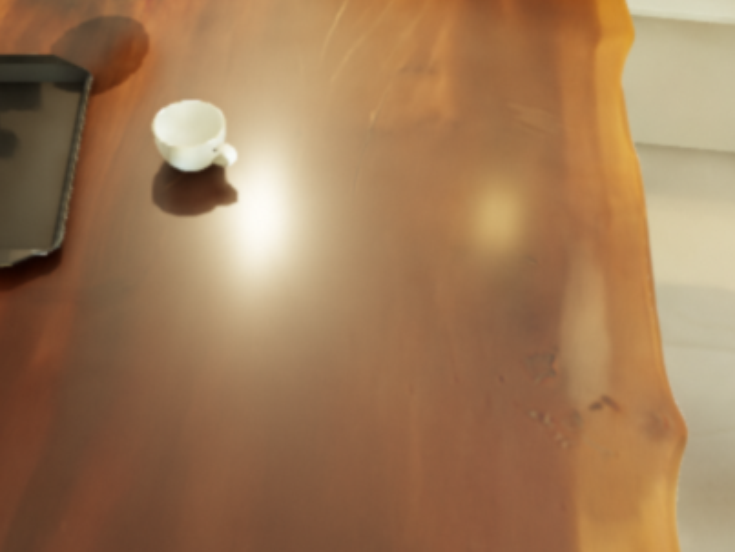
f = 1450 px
Pixel [289, 241] and the white cup @ [190, 121]: distance? 26 centimeters.
Does pixel [261, 328] or pixel [383, 19] sit farther from the camera? Pixel [383, 19].
From this vantage point, how far off is pixel [533, 514]? 169 centimeters.
